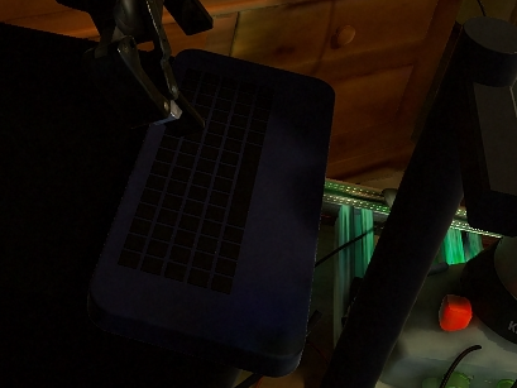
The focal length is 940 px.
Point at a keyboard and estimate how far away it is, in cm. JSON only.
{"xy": [242, 218], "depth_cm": 80.5}
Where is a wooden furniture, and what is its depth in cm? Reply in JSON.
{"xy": [306, 19], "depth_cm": 184.8}
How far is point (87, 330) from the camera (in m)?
0.79
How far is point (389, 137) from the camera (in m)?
2.25
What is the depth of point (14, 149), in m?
0.87
